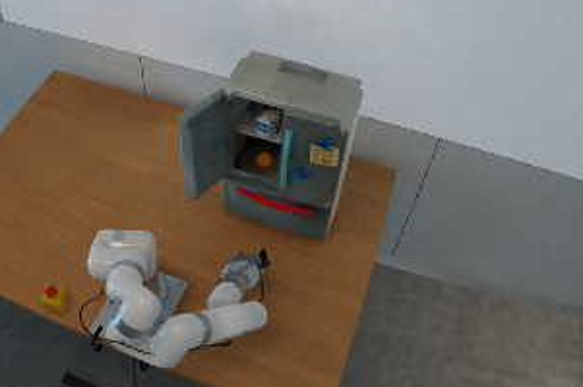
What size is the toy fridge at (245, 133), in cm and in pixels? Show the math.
Real size ≈ 51.3 cm
Edges: (180, 116), (348, 162)
Size in the image = √((348 − 180)² + (162 − 116)²) = 174 px
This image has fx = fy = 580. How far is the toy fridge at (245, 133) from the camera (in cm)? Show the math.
Distance = focal length × real size / size in the image = 580 × 51.3 / 174 = 171.0 cm
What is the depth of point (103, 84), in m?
2.543
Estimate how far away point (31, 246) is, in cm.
195.7
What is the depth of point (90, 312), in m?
1.783
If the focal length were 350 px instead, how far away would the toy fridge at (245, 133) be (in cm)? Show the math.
Distance = focal length × real size / size in the image = 350 × 51.3 / 174 = 103.2 cm
